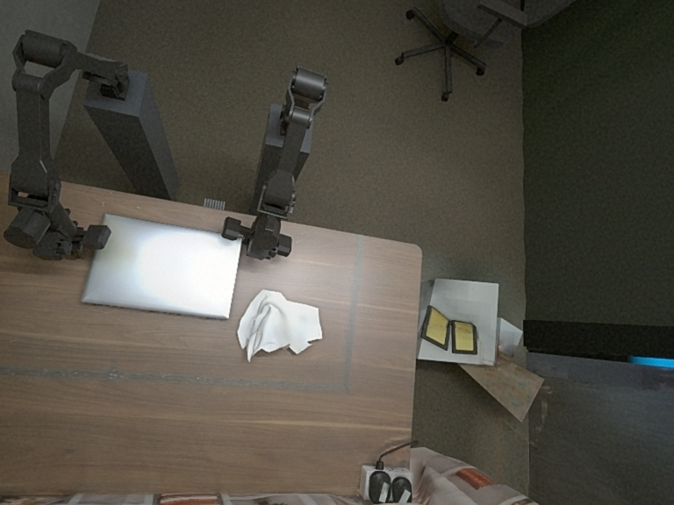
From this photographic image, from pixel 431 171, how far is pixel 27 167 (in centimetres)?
203.0

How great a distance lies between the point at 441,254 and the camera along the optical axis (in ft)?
7.538

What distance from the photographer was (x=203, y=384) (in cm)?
102.9

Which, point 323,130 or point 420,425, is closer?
point 420,425

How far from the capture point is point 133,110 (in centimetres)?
111.2

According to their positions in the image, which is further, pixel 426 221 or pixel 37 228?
pixel 426 221

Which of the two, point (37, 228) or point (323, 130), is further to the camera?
point (323, 130)

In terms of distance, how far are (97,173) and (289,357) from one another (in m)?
1.425

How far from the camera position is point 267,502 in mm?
937

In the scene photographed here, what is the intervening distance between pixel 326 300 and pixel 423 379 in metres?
1.210

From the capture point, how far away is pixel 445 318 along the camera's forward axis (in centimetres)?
186.5

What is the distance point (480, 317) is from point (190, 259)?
4.738 ft

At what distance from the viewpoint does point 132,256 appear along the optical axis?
3.358ft

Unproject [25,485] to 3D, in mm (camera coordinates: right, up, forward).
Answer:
(-706, -529, 890)

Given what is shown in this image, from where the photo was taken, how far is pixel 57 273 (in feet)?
3.230

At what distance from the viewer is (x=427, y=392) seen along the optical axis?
6.941ft

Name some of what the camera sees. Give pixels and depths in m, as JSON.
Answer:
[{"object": "white cloth", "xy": [271, 330], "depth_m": 1.032}, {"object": "laptop", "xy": [142, 256], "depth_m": 1.030}, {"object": "power strip", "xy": [383, 487], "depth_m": 1.040}]

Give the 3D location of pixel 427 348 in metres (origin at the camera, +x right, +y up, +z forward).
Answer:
(0.424, -0.449, 1.829)
